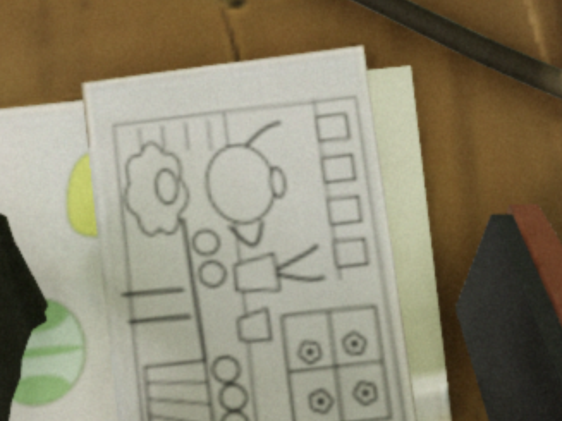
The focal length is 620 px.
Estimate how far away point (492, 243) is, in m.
0.09
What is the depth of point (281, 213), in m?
0.12
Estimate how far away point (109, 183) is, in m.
0.12
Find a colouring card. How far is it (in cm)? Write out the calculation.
Position in the image: (196, 323)
Endpoints: (103, 285), (391, 249)
Apparent size = sqrt((391 - 103)^2 + (285 - 249)^2) = 290 px
Real size ≈ 5.7 cm
Distance from the camera = focal length * real size / apparent size = 620 * 5.7 / 290 = 12.2 cm
